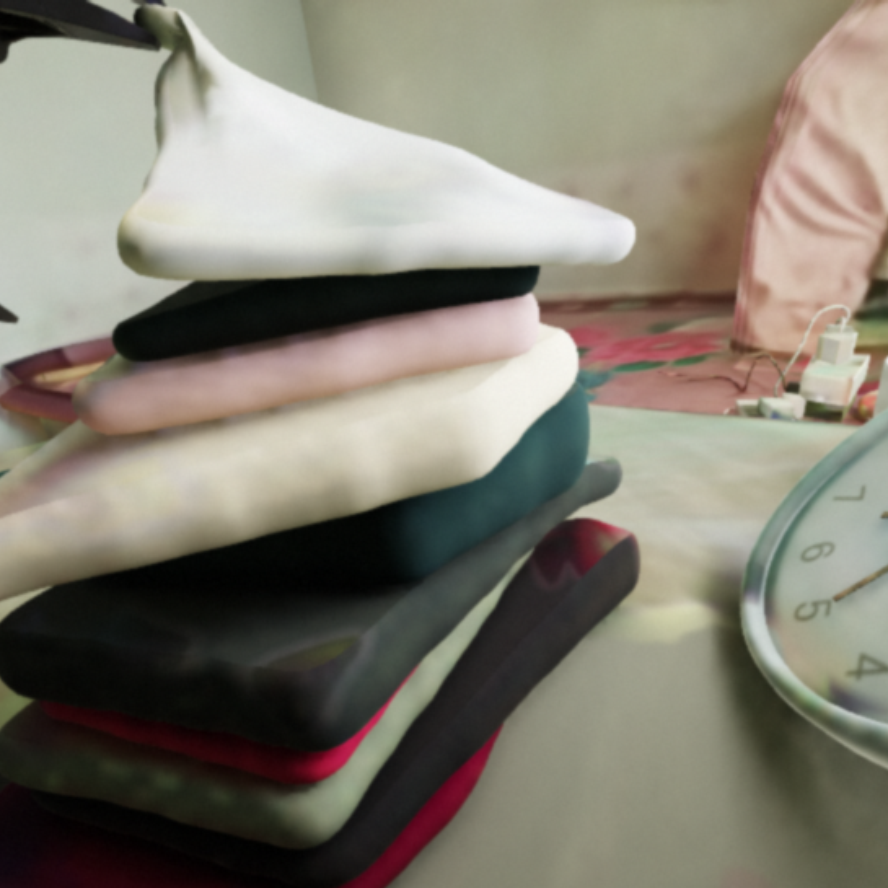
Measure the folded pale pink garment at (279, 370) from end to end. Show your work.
Real size ≈ 19.3 cm
Endpoints: (71, 401), (538, 333)
Size in pixels = √((538 − 71)² + (401 − 333)²) = 472 px
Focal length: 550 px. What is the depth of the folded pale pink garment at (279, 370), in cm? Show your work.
Distance = focal length × real size / size in pixels = 550 × 19.3 / 472 = 22.5 cm
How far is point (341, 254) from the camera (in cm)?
18.9
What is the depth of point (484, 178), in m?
0.250
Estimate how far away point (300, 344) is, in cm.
22.9
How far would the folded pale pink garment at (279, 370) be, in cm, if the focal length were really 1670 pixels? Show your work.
Distance = focal length × real size / size in pixels = 1670 × 19.3 / 472 = 68.3 cm
